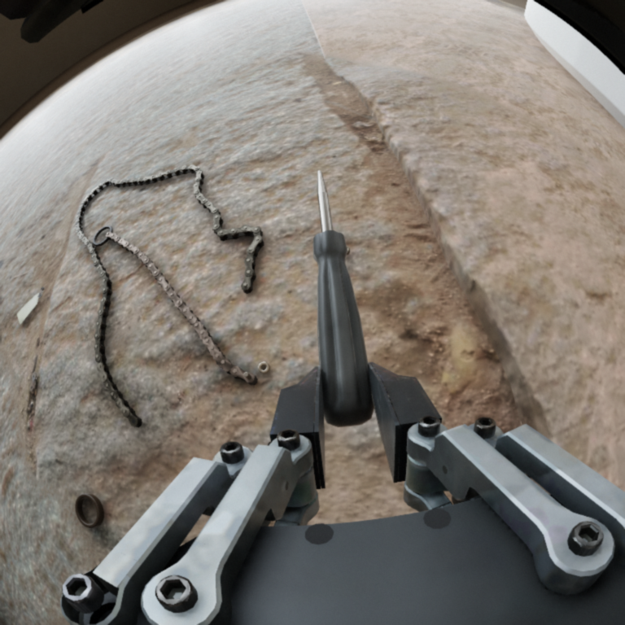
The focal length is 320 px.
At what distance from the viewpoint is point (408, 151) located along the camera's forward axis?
0.307 metres

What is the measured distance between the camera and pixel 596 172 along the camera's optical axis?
0.816 feet

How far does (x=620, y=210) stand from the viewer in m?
0.222

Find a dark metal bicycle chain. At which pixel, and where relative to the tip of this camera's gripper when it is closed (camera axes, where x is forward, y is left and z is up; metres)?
(254,251), offset (0.143, 0.065, 0.079)

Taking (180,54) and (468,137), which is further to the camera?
(180,54)

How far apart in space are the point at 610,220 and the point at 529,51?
585mm

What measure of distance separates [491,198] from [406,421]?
0.261m

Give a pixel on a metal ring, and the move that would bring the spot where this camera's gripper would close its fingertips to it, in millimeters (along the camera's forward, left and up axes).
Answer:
(80, 513), offset (59, 220, -155)

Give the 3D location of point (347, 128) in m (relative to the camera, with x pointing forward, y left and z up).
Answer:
(0.369, -0.046, 0.238)

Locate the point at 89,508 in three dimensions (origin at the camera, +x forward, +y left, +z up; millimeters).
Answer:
(202, 199, -175)

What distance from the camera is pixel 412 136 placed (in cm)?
32.3

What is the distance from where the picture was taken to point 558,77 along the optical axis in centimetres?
37.1

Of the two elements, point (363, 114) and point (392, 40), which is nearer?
point (363, 114)

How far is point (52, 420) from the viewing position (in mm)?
241

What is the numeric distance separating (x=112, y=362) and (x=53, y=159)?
0.695m

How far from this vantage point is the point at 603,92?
0.922ft

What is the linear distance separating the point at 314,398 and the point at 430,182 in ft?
0.860

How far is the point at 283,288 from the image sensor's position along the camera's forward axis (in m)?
0.270
